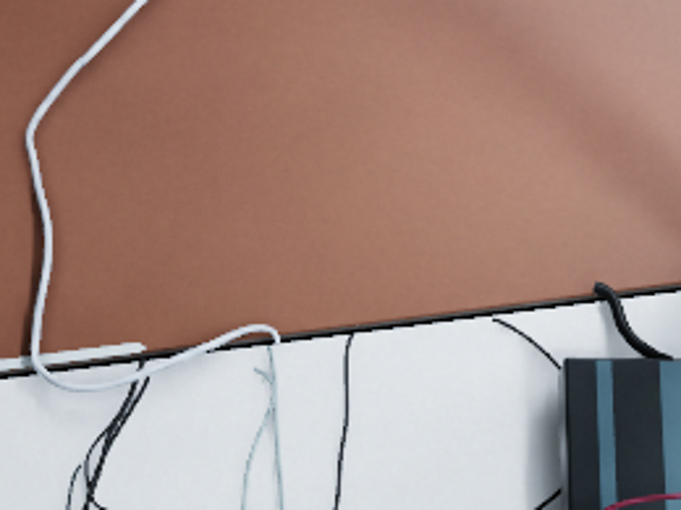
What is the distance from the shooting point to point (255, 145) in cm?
191.3

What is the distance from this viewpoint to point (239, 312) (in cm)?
186.2

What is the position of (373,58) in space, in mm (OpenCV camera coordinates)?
(27, -160, 1944)

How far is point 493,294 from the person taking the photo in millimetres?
1874

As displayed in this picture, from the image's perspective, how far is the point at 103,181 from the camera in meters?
1.897

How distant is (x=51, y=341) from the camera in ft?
6.065

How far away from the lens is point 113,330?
185.3 centimetres

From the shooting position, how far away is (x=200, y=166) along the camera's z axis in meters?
1.905

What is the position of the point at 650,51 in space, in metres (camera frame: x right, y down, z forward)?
(0.255, -0.168, 1.954)

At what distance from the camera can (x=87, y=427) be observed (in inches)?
71.93

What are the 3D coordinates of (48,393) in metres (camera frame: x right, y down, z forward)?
(-0.223, 0.106, 1.836)

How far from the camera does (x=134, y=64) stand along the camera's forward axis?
6.349 feet
